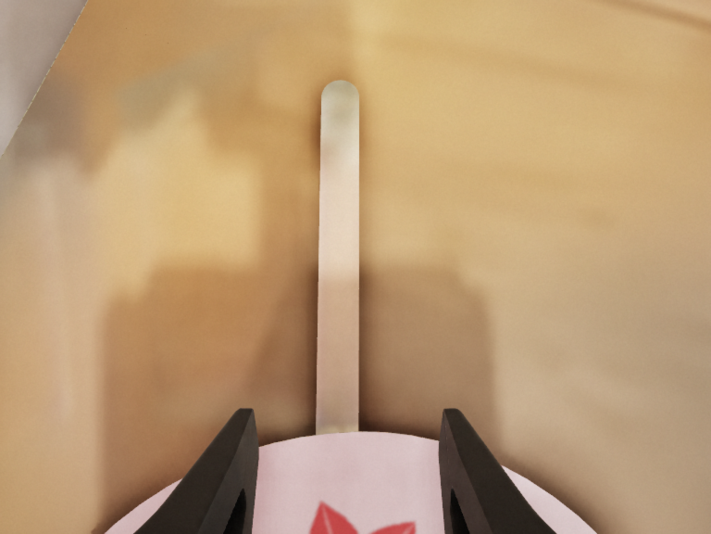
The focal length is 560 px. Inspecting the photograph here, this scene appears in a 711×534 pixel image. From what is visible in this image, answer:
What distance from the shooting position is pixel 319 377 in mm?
147

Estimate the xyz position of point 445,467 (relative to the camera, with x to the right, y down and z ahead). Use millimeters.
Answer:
(18, 39, 110)

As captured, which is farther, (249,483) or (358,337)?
(358,337)

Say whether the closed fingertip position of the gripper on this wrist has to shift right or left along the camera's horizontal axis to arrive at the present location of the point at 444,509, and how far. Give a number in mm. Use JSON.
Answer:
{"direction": "right", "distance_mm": 19}

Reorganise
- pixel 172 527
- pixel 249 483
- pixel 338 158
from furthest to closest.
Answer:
1. pixel 338 158
2. pixel 249 483
3. pixel 172 527

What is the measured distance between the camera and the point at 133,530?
13.8 centimetres

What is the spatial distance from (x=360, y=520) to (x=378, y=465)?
0.014 m

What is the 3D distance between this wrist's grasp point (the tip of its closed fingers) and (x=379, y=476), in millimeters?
32

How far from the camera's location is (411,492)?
0.140 m

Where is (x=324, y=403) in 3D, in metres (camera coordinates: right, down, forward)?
(-0.008, 0.036, 0.146)

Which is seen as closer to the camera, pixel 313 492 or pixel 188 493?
pixel 188 493

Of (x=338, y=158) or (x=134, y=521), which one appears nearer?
(x=134, y=521)

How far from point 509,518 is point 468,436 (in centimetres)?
2.3

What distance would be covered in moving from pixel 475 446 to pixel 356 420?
0.053m

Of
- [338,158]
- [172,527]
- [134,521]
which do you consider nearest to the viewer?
[172,527]

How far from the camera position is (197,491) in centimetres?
8.5

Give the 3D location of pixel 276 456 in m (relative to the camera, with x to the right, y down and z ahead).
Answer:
(-0.020, 0.048, 0.142)

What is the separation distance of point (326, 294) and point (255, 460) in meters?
0.051

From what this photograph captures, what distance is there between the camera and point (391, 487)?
0.461 ft

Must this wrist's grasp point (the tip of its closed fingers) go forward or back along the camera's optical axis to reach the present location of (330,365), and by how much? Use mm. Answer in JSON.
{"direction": "forward", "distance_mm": 31}

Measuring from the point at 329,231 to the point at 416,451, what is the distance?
0.063 meters

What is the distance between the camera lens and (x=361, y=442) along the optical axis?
5.62 inches

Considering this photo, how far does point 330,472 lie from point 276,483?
14 mm

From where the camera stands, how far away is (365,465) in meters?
0.142

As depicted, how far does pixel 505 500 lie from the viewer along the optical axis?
0.083 meters

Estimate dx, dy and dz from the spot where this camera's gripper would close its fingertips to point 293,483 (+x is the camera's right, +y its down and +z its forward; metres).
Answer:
(-0.014, 0.021, 0.024)

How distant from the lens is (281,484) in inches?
5.53
